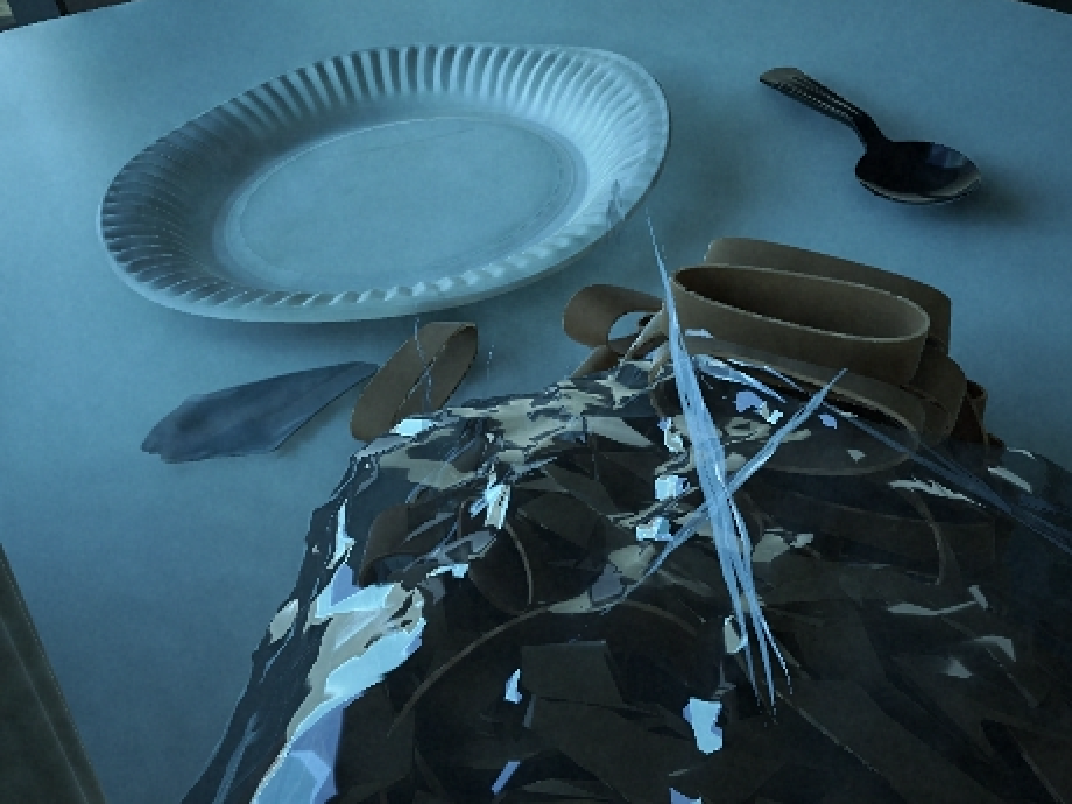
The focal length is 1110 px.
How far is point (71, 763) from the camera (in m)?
0.148
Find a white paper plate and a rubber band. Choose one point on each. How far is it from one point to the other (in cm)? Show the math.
White paper plate: pixel (434, 164), depth: about 46.0 cm
Rubber band: pixel (863, 392), depth: about 20.2 cm
Offset in the image plane: about 14.5 cm
Depth offset = 46.0 - 20.2 = 25.8 cm
Straight-line distance = sqrt(offset in the image plane^2 + depth offset^2) = sqrt(14.5^2 + 25.8^2) = 29.6 cm
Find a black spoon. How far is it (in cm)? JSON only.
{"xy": [935, 166], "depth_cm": 40.7}
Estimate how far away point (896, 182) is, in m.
0.409
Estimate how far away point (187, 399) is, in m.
0.351
